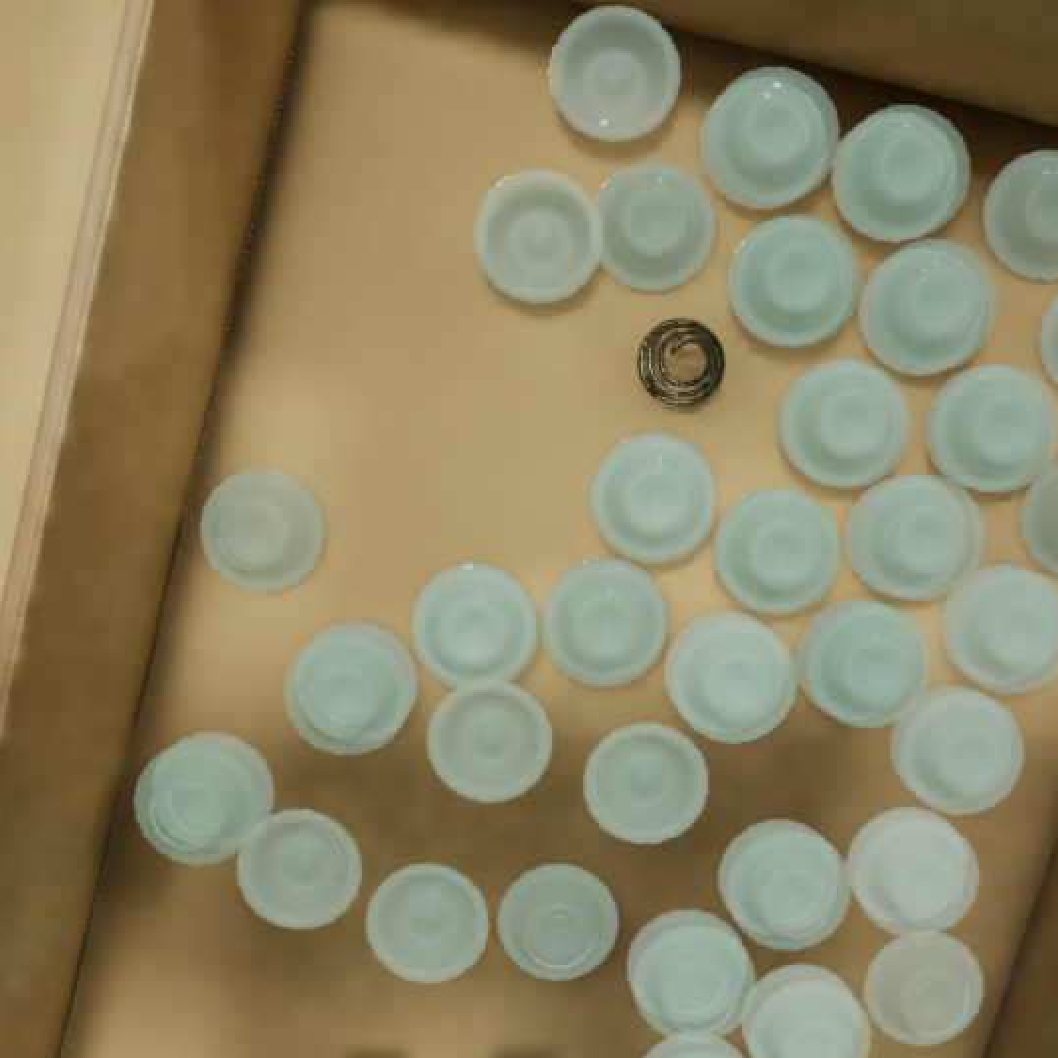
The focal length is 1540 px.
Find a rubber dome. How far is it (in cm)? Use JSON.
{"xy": [366, 710], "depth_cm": 16.1}
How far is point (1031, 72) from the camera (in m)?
0.147
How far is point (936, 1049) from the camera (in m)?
0.178
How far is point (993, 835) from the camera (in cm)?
17.5
